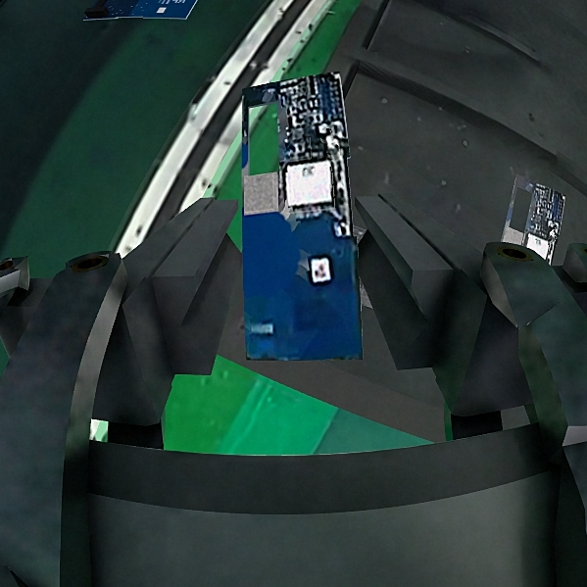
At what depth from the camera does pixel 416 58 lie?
187 mm

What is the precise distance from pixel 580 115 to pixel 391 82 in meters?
0.161

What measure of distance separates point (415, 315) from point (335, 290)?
4.2 centimetres

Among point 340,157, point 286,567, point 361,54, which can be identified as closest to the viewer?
point 286,567

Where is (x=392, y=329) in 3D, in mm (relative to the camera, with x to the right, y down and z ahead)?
(20, 8, 72)

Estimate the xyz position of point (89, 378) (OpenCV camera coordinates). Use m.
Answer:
(-0.018, 0.008, 0.028)

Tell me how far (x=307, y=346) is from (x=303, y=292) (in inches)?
0.65

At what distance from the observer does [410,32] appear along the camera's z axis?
0.618 ft

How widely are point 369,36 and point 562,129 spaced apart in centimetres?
15.2

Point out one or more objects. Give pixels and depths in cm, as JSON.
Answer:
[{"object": "metal rail", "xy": [204, 148], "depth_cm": 18.8}, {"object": "blue board", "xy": [286, 313], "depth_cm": 11.1}, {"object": "circuit board", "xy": [544, 209], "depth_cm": 17.7}]

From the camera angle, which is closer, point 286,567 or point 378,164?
point 286,567

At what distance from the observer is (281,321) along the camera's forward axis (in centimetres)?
11.1

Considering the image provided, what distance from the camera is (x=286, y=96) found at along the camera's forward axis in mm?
113

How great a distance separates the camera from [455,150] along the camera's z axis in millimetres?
185

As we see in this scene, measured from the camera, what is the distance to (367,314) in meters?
0.182

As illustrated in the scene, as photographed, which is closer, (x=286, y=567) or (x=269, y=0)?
(x=286, y=567)

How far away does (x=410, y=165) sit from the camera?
0.185 meters

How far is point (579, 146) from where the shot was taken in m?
0.186
